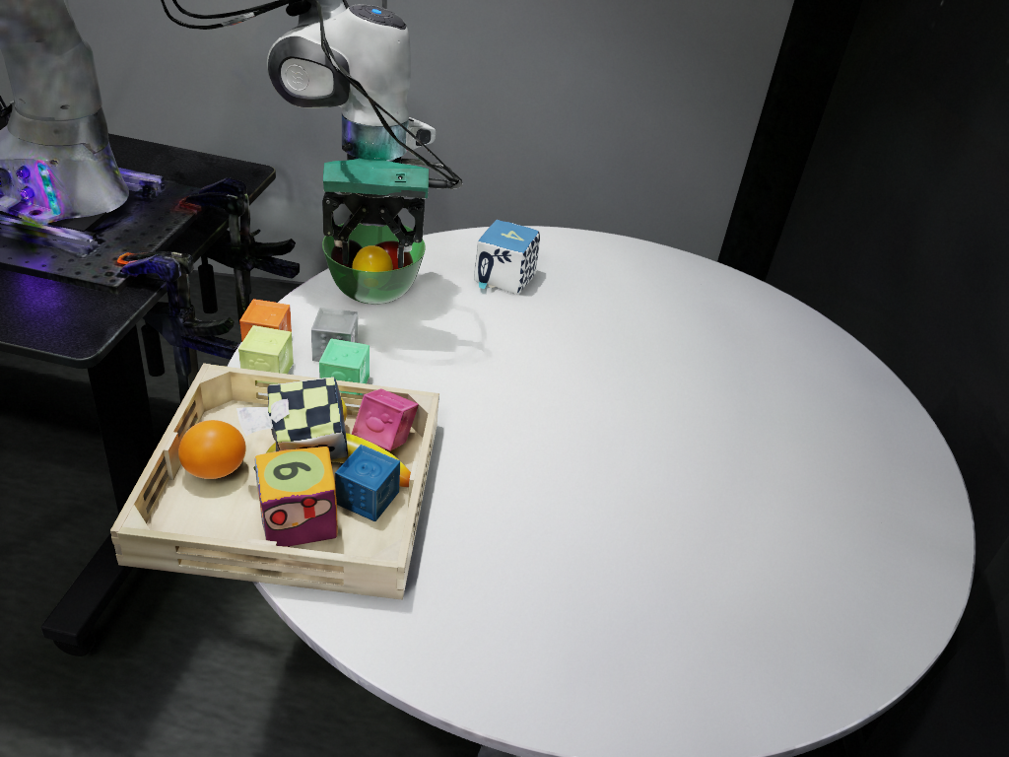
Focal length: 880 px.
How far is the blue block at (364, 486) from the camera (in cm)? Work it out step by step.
Actual size ≈ 7.5 cm
Endpoints: (353, 512), (380, 452)
Size in the image = √((380 − 353)² + (512 − 452)²) = 66 px
Distance from the camera = focal length × actual size / size in the image = 880 × 7.5 / 66 = 100.0 cm
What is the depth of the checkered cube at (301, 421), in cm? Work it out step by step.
Actual size ≈ 11.1 cm
Endpoints: (242, 429), (343, 417)
Size in the image = √((343 − 242)² + (429 − 417)²) = 102 px
Distance from the camera = focal length × actual size / size in the image = 880 × 11.1 / 102 = 95.8 cm
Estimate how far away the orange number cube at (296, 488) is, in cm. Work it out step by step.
Actual size ≈ 10.4 cm
Endpoints: (291, 449), (303, 544)
Size in the image = √((303 − 291)² + (544 − 449)²) = 96 px
Distance from the camera = focal length × actual size / size in the image = 880 × 10.4 / 96 = 95.3 cm
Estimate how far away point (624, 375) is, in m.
1.275
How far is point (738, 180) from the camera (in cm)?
240.3
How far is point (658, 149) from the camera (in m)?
2.357
